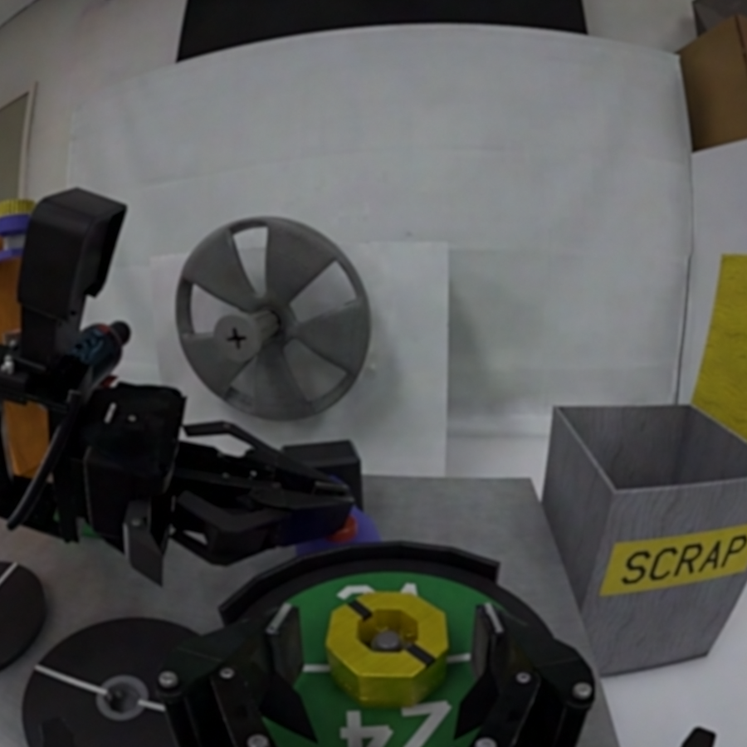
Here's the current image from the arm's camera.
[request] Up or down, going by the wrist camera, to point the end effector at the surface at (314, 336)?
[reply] Up
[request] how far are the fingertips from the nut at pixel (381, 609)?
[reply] 9 millimeters
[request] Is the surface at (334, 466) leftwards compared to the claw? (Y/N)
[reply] Y
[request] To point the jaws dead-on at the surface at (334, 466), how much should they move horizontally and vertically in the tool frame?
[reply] 51 millimeters left and 18 millimeters up
